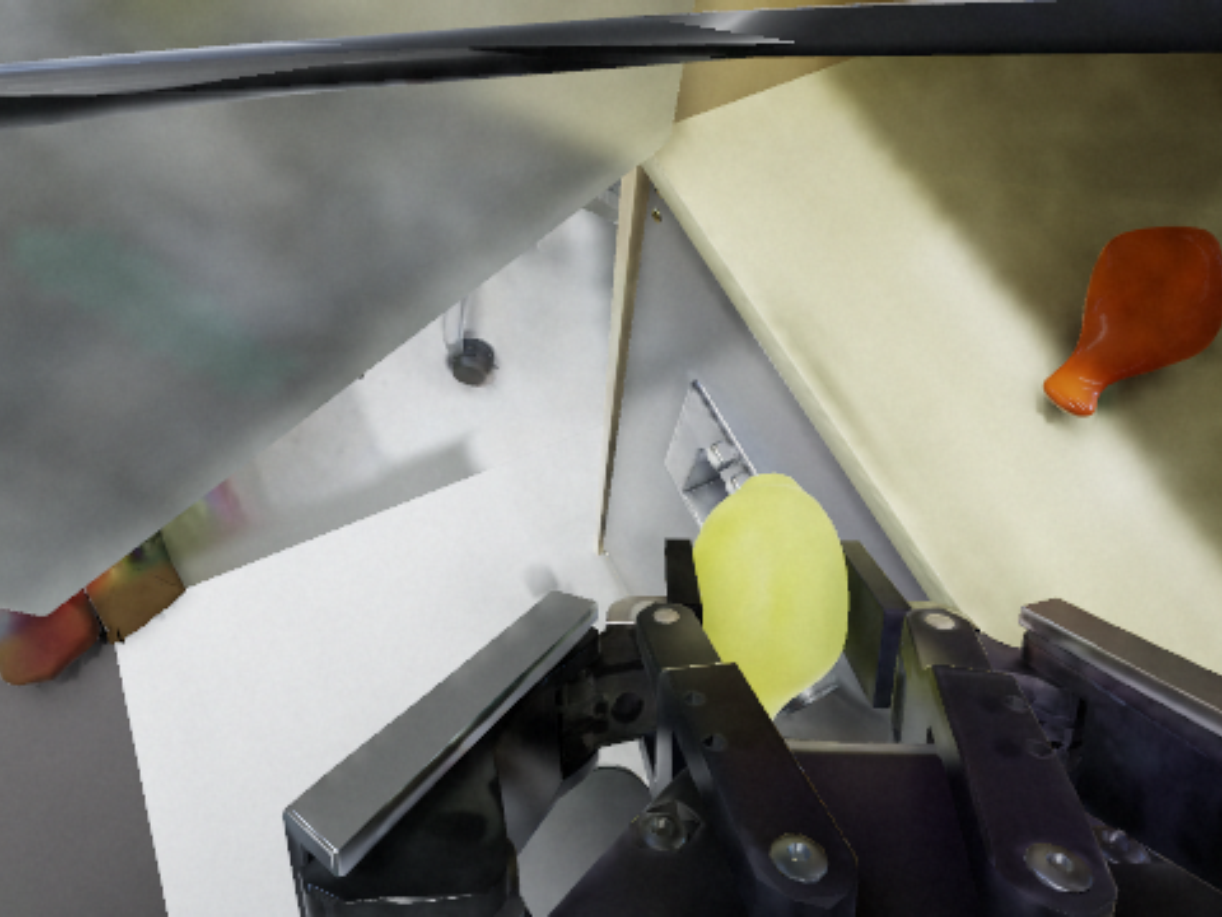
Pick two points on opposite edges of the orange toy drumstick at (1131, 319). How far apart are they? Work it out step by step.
Physical size ≈ 4.0 cm
Edge pixels: (1085, 299), (1204, 350)
Apparent size = √((1204 - 1085)² + (350 - 299)²) = 129 px
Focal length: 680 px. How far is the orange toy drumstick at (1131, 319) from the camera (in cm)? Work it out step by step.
Distance from the camera = focal length · physical size / apparent size = 680 · 4.0 / 129 = 21.1 cm
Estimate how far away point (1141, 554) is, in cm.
21.2
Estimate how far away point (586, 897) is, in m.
0.071
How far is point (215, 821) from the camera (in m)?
0.818
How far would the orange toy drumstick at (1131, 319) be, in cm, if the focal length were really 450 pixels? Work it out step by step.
Distance from the camera = focal length · physical size / apparent size = 450 · 4.0 / 129 = 14.0 cm
